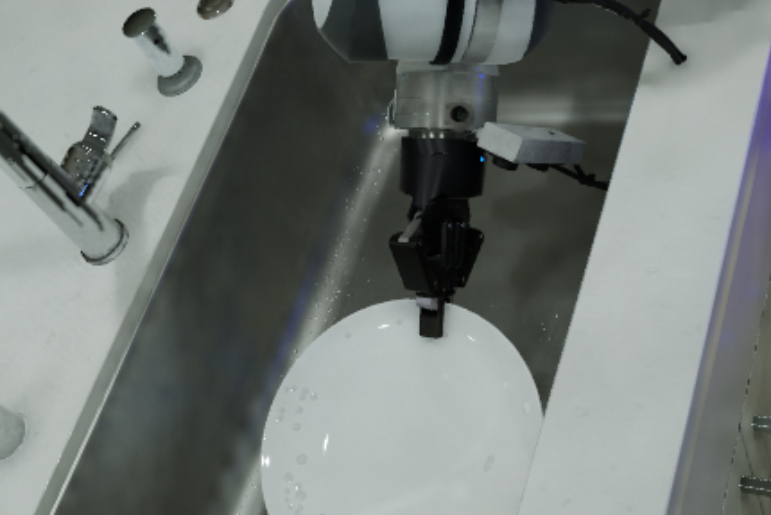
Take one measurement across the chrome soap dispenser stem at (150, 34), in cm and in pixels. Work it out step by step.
Physical size ≈ 6.9 cm
Opposite edges: (132, 14), (180, 67)
Size in the image = √((180 − 132)² + (67 − 14)²) = 72 px
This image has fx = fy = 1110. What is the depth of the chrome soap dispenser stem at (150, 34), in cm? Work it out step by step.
Depth = focal length × physical size ÷ size in the image = 1110 × 6.9 ÷ 72 = 106.4 cm
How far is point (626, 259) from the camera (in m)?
0.806
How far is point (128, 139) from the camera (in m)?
1.117
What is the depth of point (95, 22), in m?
1.253
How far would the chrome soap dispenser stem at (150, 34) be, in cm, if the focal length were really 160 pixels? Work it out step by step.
Depth = focal length × physical size ÷ size in the image = 160 × 6.9 ÷ 72 = 15.3 cm
